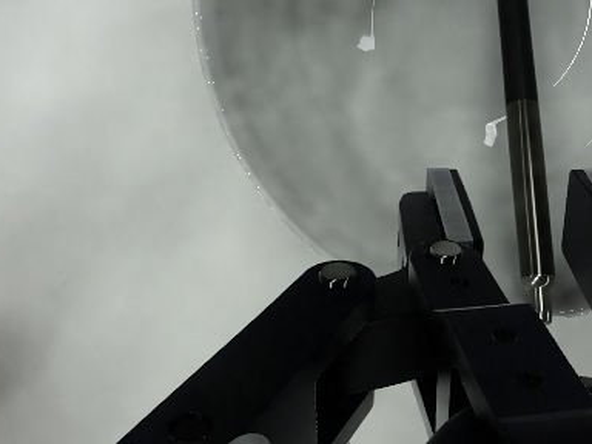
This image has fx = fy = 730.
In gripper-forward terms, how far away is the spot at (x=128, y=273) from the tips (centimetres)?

In the gripper's forward direction, the gap from the tips to the spot at (x=128, y=273) measures 8.2 cm.

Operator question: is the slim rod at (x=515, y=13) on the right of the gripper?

Yes.

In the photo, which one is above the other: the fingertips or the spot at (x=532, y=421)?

In the photo, the fingertips are above the spot at (x=532, y=421).

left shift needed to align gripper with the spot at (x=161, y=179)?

Yes.

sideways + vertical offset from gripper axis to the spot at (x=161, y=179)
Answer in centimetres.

To center the spot at (x=161, y=179) on the tool axis, the gripper moves 10.3 cm left and 2.7 cm down.

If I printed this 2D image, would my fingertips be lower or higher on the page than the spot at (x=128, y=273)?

In the 2D image, the fingertips appear higher than the spot at (x=128, y=273).

